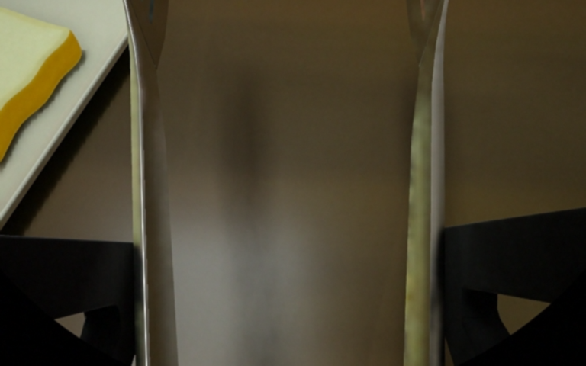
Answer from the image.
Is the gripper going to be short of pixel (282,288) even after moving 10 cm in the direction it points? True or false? False
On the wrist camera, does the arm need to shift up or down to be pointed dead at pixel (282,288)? Down
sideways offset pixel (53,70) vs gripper 9.6 cm left
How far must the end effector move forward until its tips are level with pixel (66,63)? 12.5 cm
